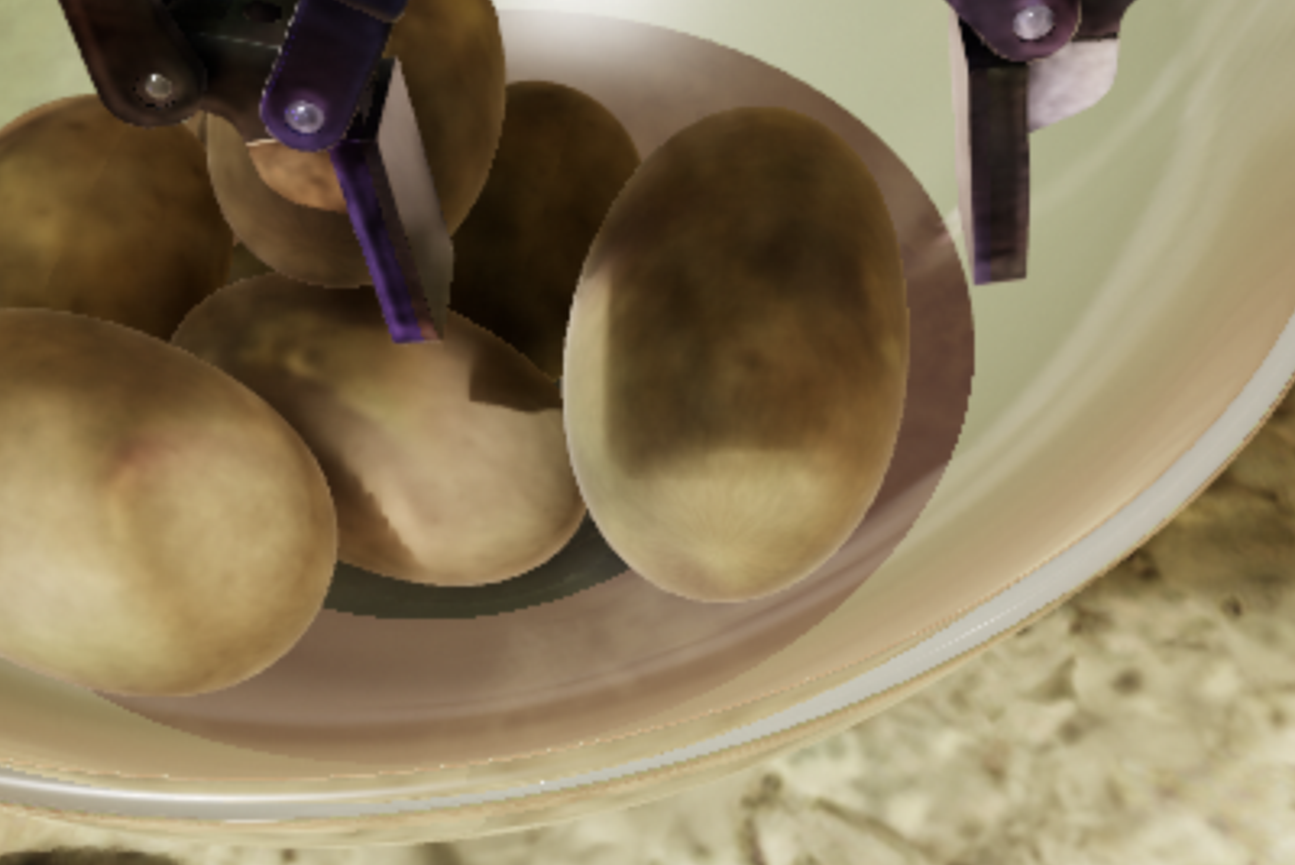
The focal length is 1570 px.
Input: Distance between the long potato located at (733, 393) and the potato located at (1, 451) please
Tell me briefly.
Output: Estimated: 10.0 cm.
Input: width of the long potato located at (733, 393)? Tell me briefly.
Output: It measures about 5.4 cm.
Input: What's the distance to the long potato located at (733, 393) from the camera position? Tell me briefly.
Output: Somewhere near 22.1 cm.
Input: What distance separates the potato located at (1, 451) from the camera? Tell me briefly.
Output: It's roughly 21.3 cm from the lens.
